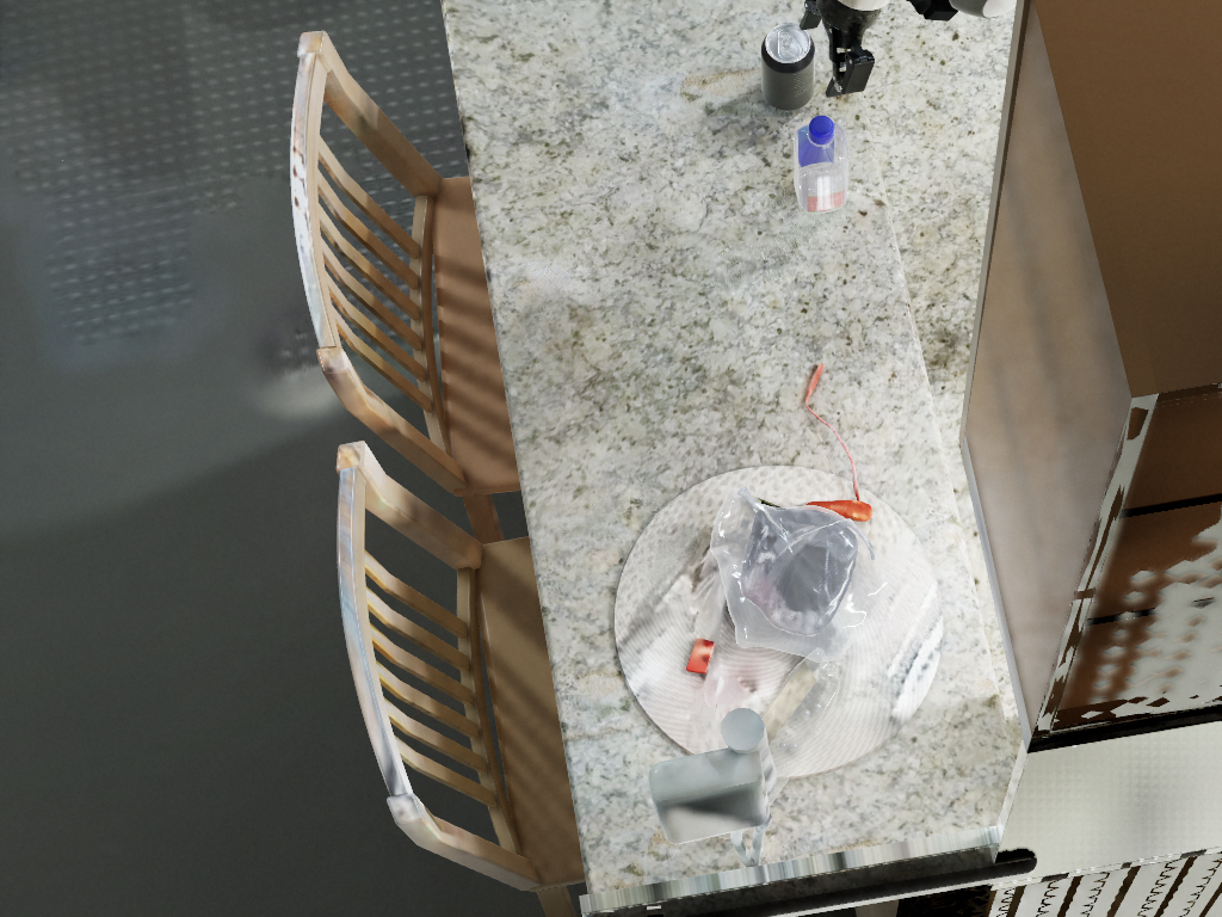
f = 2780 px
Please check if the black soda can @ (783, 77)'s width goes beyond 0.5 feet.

no

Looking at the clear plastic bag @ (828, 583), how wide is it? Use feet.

That'd be about 0.6 feet.

